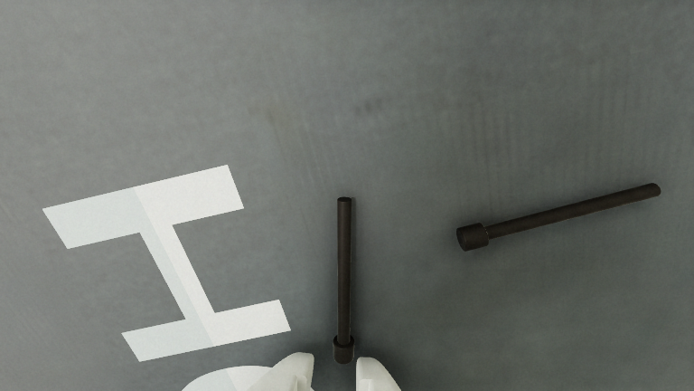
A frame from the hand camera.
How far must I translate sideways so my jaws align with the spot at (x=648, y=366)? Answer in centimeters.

right 9.4 centimeters

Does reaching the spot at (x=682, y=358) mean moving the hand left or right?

right

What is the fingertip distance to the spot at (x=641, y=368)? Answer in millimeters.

~93 millimeters

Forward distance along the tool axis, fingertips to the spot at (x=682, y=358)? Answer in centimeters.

~0.5 centimeters

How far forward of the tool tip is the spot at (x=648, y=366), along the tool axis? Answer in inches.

~0.2 inches

